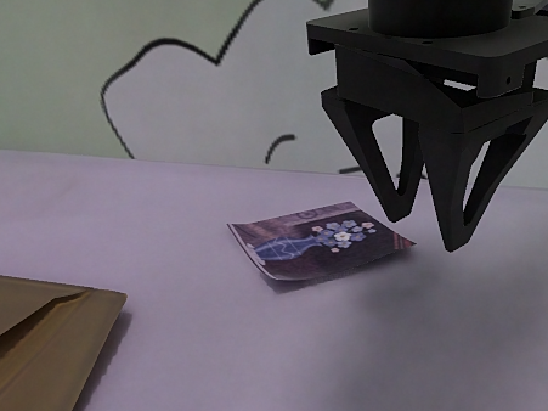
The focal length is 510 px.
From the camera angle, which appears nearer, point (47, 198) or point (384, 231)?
point (384, 231)

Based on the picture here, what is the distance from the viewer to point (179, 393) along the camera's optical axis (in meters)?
0.236

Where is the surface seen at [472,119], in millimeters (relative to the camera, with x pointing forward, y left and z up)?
(180, -71, 31)

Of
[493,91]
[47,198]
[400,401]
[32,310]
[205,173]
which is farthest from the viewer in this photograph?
[205,173]

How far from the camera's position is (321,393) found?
23.0 centimetres

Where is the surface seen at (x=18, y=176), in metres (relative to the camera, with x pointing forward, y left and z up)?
(0.461, 0.210, 0.021)

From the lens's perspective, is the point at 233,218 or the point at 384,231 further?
the point at 233,218

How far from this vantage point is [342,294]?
295 millimetres

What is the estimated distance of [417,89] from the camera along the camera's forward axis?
7.62 inches

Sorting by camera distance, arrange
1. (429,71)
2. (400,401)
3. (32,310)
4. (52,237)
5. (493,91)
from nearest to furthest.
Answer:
(493,91), (400,401), (429,71), (32,310), (52,237)

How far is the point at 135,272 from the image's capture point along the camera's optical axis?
0.326m

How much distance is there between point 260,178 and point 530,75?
0.264 m

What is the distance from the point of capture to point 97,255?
345 mm

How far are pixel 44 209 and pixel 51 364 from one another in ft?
0.600

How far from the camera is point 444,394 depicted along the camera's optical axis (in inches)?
8.80

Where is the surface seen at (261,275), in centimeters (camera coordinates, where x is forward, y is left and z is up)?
(31.7, 0.7, -4.4)

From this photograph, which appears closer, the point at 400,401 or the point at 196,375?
the point at 400,401

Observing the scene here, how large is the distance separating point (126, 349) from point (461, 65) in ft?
0.674

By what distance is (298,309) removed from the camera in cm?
28.6

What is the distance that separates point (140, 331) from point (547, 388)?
20.9cm

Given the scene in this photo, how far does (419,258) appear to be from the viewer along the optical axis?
1.069 feet

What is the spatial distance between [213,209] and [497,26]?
9.98 inches
